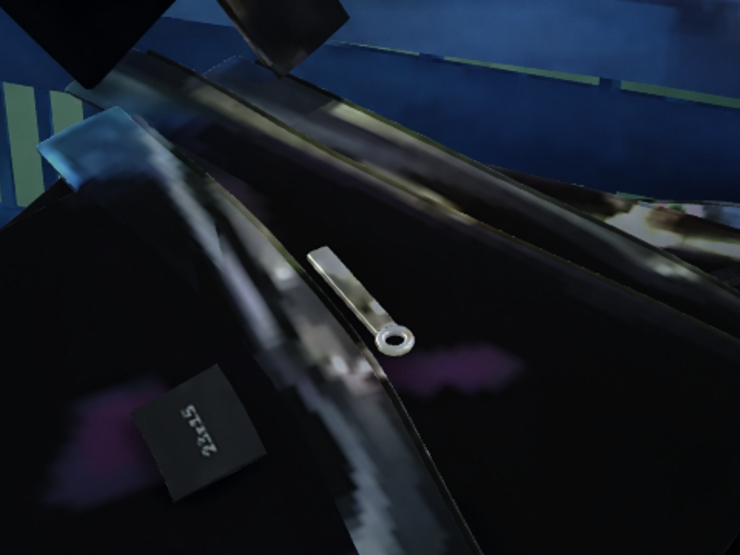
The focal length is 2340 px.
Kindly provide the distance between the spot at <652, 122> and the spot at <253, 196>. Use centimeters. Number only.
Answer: 13.9
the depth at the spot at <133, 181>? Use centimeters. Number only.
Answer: 65.5
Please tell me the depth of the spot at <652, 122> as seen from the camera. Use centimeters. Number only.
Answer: 72.4
